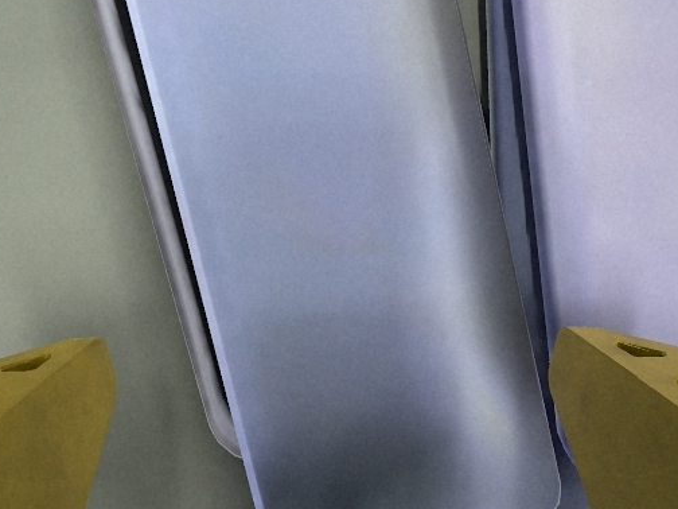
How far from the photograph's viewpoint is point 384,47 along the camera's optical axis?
0.10m

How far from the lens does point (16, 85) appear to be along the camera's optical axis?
0.12 m

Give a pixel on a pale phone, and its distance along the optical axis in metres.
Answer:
[304,24], 0.097 metres

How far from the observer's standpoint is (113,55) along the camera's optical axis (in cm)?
10.9

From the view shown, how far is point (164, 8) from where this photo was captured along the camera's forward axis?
97 millimetres

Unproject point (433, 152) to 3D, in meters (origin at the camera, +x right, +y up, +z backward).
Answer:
(0.019, 0.021, -0.104)

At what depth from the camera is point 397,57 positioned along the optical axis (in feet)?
0.32

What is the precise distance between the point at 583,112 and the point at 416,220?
38 mm

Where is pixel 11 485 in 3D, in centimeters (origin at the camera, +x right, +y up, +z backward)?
(-4.2, -2.8, -7.0)

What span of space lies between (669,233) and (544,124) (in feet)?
0.11

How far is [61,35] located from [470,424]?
0.13 meters

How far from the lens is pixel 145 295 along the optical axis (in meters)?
0.14

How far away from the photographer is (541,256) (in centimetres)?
11.6

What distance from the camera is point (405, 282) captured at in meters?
0.11
